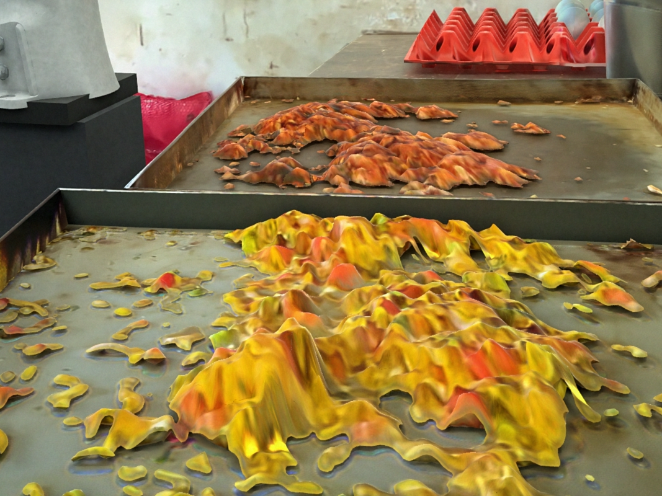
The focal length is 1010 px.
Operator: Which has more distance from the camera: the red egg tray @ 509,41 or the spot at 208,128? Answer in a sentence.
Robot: In this photo, of the spot at 208,128 and the red egg tray @ 509,41, the more distant one is the red egg tray @ 509,41.
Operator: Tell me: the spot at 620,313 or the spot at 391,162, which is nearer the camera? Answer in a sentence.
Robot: Checking the spot at 620,313 against the spot at 391,162, the one with less depth is the spot at 620,313.
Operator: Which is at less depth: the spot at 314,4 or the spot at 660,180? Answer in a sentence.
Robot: Between the spot at 660,180 and the spot at 314,4, the nearer to the camera turns out to be the spot at 660,180.
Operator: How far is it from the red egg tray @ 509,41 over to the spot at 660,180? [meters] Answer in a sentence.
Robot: Measured point to point, the red egg tray @ 509,41 and the spot at 660,180 are 0.542 meters apart.
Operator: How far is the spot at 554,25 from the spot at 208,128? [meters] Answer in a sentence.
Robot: The actual distance between the spot at 554,25 and the spot at 208,128 is close to 0.583 meters.
